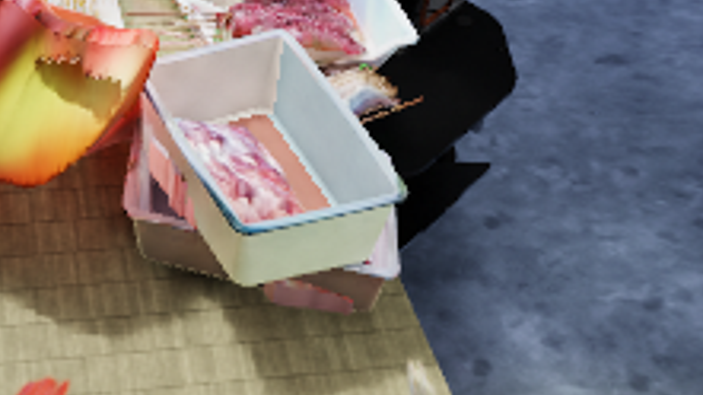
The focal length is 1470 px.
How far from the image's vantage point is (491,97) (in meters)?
2.411

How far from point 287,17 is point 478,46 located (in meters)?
0.815

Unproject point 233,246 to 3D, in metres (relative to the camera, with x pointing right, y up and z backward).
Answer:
(-0.109, -0.046, -1.363)

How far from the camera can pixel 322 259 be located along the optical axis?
141.6 cm

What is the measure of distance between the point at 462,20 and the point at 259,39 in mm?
1071

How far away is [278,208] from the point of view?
1453 mm

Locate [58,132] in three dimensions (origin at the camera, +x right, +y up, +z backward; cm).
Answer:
(-27.1, 6.0, -134.4)

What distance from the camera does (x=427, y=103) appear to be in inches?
93.68

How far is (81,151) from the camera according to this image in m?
1.329

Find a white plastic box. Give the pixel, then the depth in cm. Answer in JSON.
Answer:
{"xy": [335, 227], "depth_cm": 138.4}

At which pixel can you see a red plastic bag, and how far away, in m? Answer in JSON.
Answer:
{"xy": [36, 81], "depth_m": 1.353}

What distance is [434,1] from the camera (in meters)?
2.537

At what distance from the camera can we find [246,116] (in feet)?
5.121

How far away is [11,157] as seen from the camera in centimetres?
135.7

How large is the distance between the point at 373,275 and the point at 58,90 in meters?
0.355
